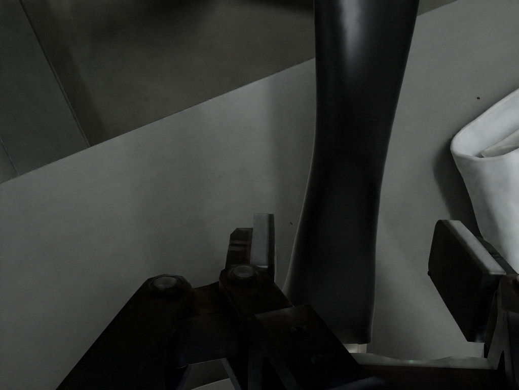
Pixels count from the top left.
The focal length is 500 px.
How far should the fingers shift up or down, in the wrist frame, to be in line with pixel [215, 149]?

up by 0.012 m

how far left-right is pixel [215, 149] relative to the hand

left by 0.051 m

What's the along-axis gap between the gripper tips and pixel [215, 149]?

0.066 m

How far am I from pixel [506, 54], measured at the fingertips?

0.135 m

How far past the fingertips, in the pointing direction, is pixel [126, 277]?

0.049 m

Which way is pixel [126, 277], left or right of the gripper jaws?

left

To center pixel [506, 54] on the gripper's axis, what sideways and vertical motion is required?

right by 0.085 m; up by 0.052 m

